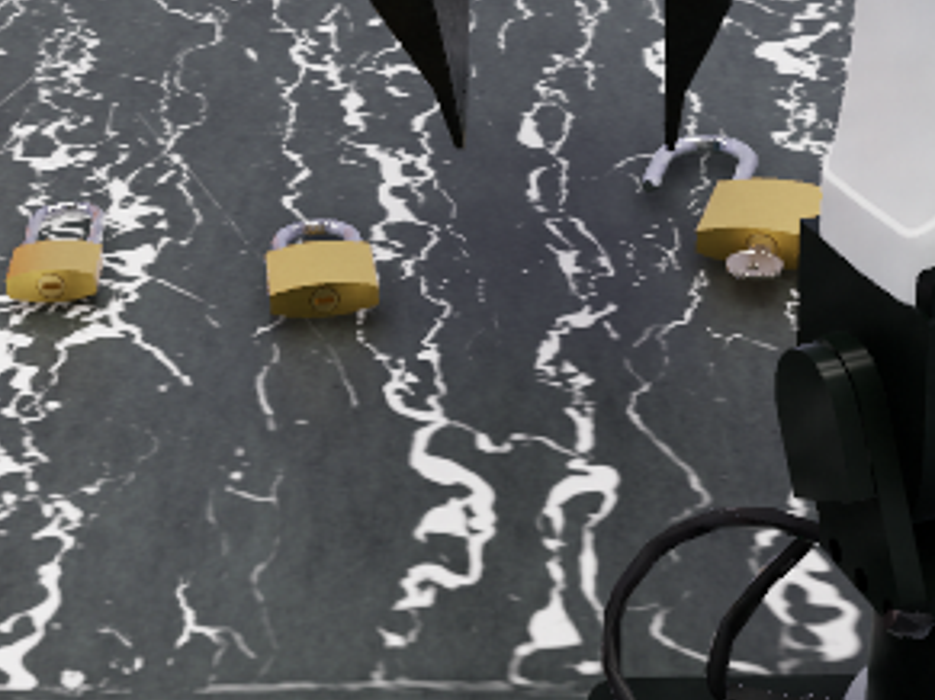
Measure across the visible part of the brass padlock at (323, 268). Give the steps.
True size ≈ 3.7 cm
Opposite edges: (267, 268), (375, 268)
Size in the image = 375 − 267 = 108 px
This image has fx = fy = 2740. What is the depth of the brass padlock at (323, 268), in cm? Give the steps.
Distance = focal length × true size ÷ size in the image = 2740 × 3.7 ÷ 108 = 93.9 cm
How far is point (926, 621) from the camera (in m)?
0.632
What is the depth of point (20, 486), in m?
0.836
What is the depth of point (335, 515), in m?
0.826
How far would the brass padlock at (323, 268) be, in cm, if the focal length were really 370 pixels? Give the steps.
Distance = focal length × true size ÷ size in the image = 370 × 3.7 ÷ 108 = 12.7 cm
